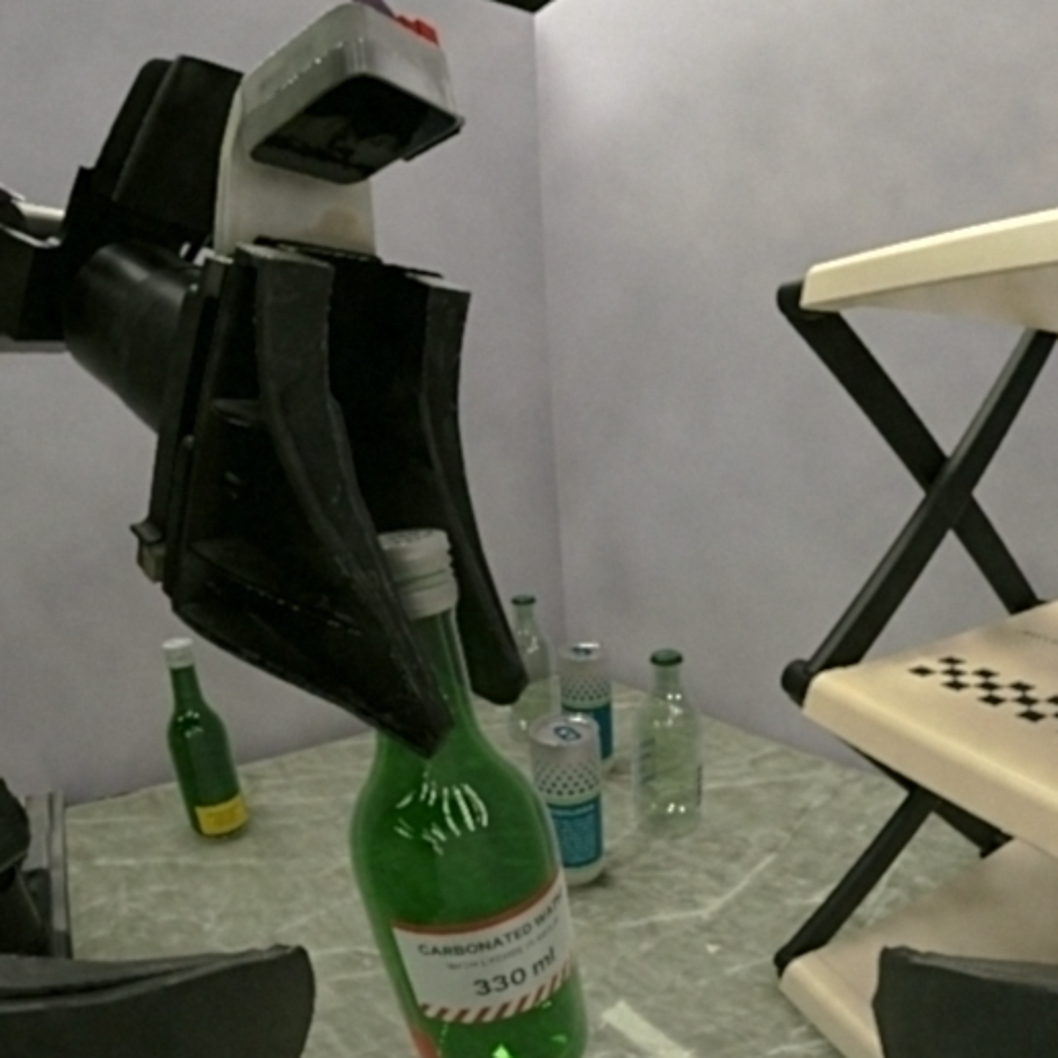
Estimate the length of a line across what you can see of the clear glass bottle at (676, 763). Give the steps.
Actual size: about 6.0 cm
Opposite edges: (632, 763), (703, 763)
Size in pixels = 703 - 632 = 71 px
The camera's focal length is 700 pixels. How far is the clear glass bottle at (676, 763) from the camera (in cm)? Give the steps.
Depth = focal length * actual size / size in pixels = 700 * 6.0 / 71 = 59.2 cm
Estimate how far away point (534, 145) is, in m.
0.928
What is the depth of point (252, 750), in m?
0.722
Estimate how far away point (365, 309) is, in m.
0.182
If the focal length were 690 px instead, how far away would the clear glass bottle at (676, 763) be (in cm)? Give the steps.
Depth = focal length * actual size / size in pixels = 690 * 6.0 / 71 = 58.3 cm
